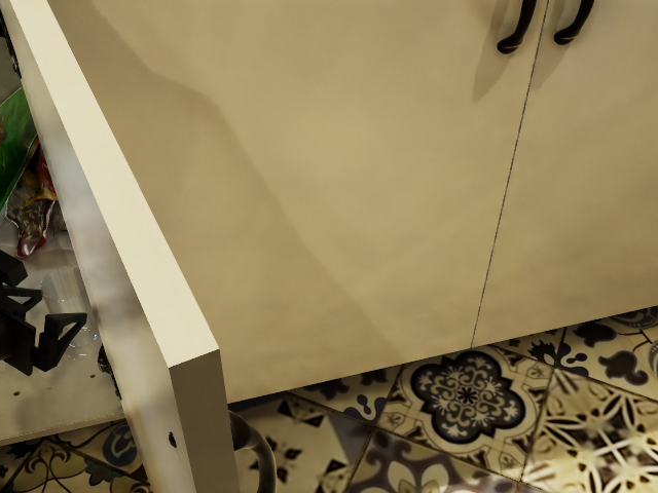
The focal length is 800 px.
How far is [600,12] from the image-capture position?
761 millimetres

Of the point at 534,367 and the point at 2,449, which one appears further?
the point at 534,367

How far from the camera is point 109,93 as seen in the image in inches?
26.50

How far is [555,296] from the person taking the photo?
107.3cm

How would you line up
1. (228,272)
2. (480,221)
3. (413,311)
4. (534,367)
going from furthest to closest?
(534,367) > (413,311) > (480,221) > (228,272)

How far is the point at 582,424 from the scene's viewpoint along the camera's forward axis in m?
1.117

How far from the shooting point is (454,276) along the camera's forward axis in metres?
0.982

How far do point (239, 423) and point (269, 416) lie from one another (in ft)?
2.557

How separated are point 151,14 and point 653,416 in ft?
2.891

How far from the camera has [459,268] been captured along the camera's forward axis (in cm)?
97.3

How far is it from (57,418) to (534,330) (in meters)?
0.647

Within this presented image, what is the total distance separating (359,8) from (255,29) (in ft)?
0.299

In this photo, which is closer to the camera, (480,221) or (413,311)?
(480,221)

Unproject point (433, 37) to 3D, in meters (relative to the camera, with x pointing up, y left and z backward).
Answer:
(0.190, -0.095, -0.726)

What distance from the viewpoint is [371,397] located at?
114.3 cm

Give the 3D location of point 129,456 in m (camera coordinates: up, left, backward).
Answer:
(-0.284, 0.270, -1.073)

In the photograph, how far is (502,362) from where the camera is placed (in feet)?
3.906
